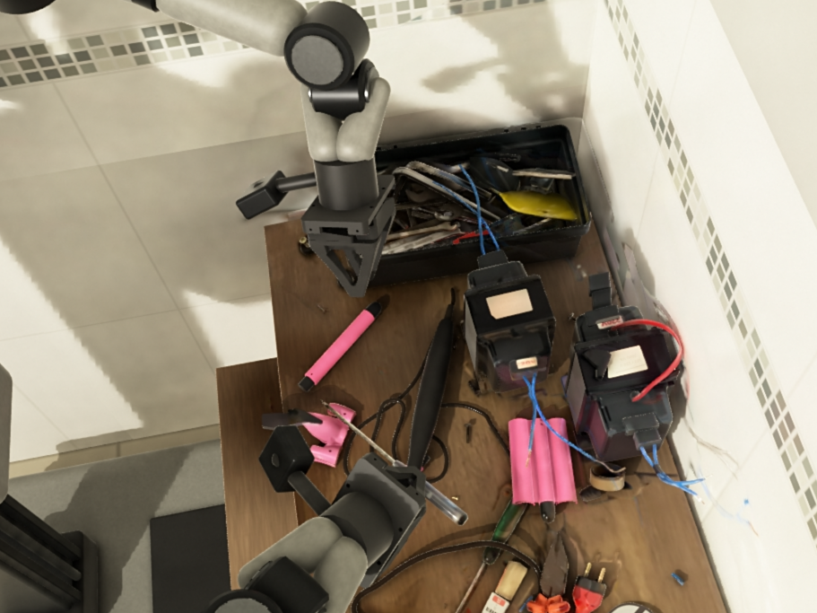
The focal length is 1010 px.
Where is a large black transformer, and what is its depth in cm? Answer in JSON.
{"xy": [604, 416], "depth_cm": 113.4}
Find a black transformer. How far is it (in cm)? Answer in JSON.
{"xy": [522, 334], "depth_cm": 120.4}
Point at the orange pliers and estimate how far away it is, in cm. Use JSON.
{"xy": [552, 584], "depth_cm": 114.3}
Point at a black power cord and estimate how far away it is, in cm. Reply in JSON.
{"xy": [396, 569], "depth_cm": 115.6}
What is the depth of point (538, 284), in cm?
123.1
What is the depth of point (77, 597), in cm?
160.0
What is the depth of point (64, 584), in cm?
155.1
